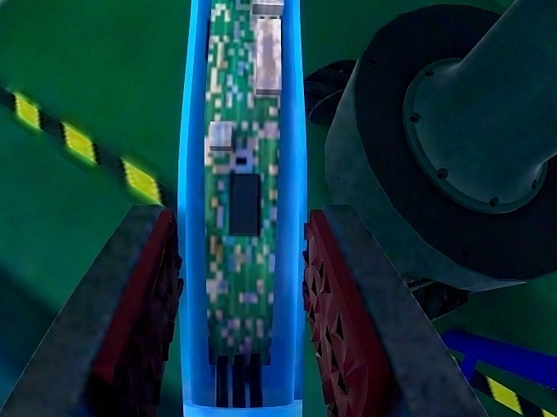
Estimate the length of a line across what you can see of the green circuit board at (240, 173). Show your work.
Physical size: about 1.4 cm
Opposite edges: (204, 172), (278, 175)
Size in pixels = sqrt((278 - 204)^2 + (175 - 172)^2) = 74 px
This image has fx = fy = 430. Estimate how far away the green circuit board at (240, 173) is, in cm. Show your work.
Depth = focal length * physical size / size in pixels = 430 * 1.4 / 74 = 8.1 cm
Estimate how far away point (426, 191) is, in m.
0.545
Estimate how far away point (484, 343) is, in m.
0.653
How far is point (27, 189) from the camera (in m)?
0.792
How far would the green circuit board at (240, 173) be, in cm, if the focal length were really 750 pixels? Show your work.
Depth = focal length * physical size / size in pixels = 750 * 1.4 / 74 = 14.2 cm
